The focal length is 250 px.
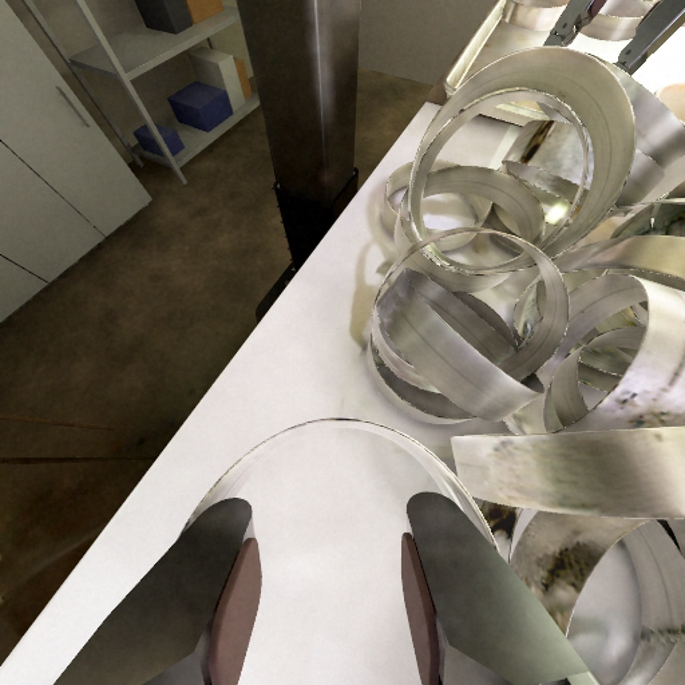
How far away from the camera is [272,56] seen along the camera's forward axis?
338mm

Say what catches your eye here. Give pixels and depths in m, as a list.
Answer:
- silver ring mold (217,493): 0.103 m
- leaning ring mold (586,86): 0.150 m

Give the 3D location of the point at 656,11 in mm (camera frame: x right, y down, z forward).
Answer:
(371, -392, 296)

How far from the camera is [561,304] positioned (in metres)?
0.16

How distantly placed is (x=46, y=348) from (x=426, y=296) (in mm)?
1796

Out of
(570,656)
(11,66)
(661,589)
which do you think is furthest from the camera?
(11,66)

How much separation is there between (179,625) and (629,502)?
5.97 inches

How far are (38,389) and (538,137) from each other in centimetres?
182.7

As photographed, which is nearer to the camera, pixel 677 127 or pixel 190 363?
pixel 677 127

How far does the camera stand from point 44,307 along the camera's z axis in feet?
4.27

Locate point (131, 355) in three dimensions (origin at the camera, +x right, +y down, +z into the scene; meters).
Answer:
(-1.006, 0.061, 1.195)

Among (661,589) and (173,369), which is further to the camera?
(173,369)

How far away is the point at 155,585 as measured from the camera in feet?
0.24

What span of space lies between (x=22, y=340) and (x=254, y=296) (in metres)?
1.13

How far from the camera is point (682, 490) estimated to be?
9.1cm

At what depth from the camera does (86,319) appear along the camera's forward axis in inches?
50.16

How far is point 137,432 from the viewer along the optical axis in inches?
41.46

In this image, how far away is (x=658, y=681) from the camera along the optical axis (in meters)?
0.14
